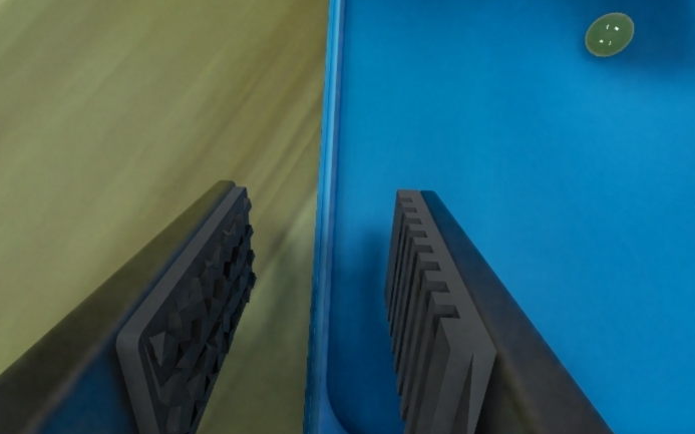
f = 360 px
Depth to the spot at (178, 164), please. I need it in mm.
~127 mm
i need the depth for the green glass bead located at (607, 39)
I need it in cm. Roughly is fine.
~13 cm
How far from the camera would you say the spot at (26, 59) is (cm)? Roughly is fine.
~13 cm
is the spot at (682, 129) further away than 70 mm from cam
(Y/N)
Y
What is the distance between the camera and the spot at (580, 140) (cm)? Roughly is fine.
~13 cm
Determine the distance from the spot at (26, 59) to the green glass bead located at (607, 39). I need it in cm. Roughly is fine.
~22 cm
